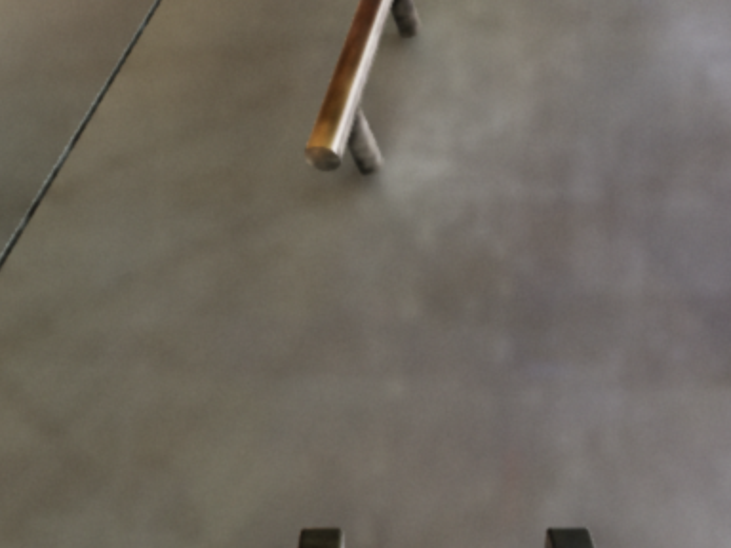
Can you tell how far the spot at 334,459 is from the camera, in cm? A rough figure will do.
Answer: Roughly 22 cm.
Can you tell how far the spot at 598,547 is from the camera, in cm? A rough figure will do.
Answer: Roughly 19 cm.
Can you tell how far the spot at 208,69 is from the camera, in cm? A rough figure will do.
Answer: Roughly 36 cm.
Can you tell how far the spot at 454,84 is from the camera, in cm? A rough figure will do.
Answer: Roughly 30 cm.
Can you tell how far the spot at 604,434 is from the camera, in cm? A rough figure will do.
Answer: Roughly 20 cm.
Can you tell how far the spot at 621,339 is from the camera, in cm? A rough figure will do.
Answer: Roughly 22 cm.
